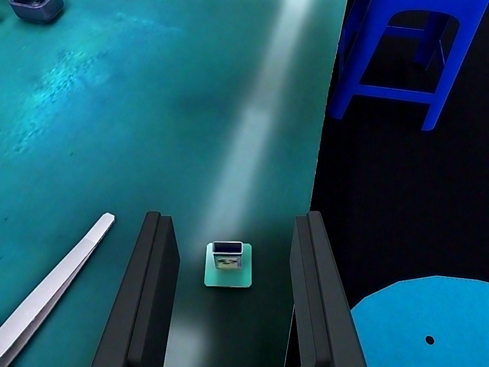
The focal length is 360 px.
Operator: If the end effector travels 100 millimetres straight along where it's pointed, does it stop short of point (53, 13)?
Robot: Yep
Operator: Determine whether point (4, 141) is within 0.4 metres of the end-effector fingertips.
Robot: Yep
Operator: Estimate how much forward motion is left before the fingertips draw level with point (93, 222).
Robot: Approximately 0.06 metres.
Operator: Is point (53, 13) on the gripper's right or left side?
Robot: From what I can see, left.
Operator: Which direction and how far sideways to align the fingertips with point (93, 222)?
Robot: Estimate: 0.08 metres to the left.
